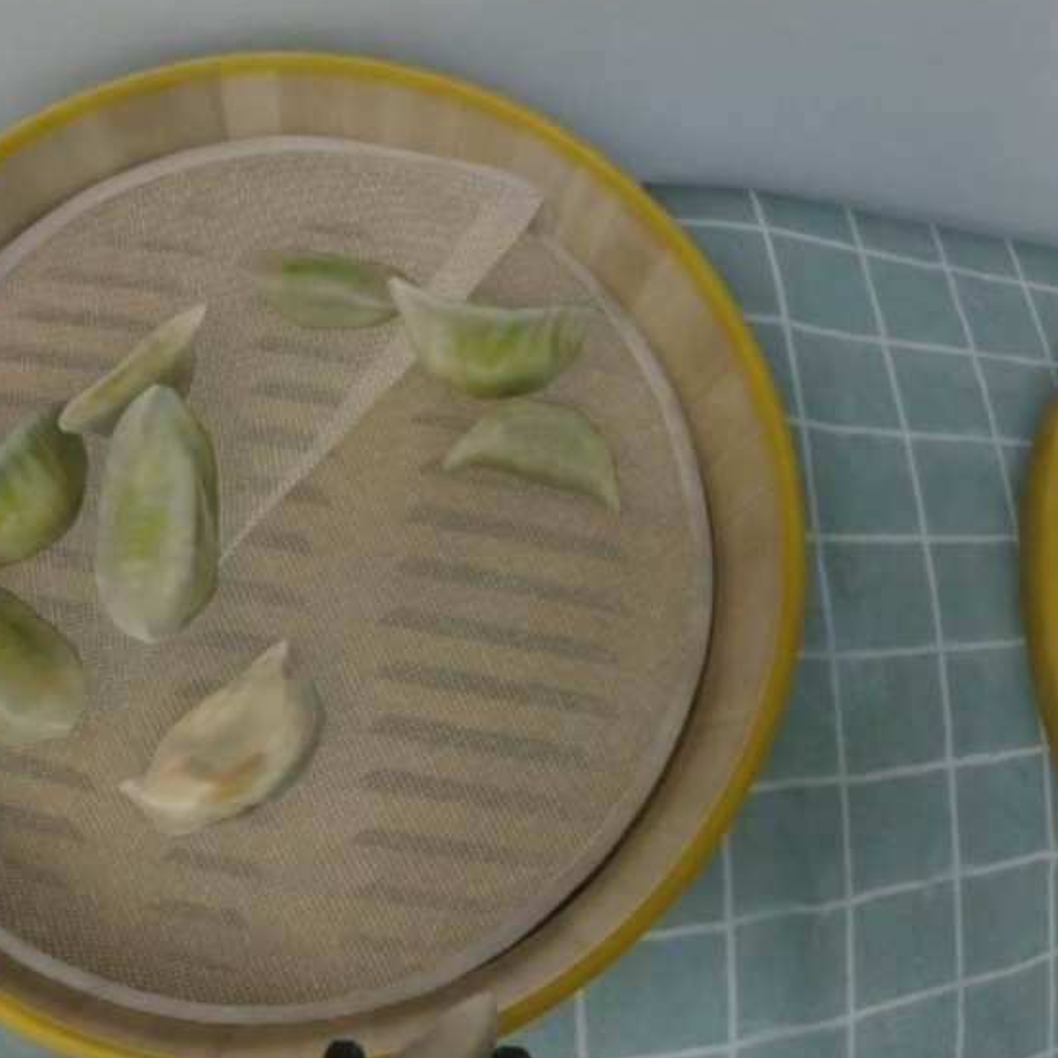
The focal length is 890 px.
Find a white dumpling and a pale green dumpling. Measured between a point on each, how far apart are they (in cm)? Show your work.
White dumpling: at (179, 792), depth ~ 19.3 cm
Pale green dumpling: at (146, 571), depth ~ 20.0 cm
Difference across the image ~ 5.1 cm
Depth difference = 20.0 - 19.3 = 0.7 cm
Total distance = sqrt(difference across the image**2 + depth difference**2) = sqrt(5.1**2 + 0.7**2) = 5.1 cm
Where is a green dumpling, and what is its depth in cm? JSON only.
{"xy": [27, 486], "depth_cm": 20.2}
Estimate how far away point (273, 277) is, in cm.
21.7
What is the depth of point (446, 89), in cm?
20.7
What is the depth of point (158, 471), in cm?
20.2
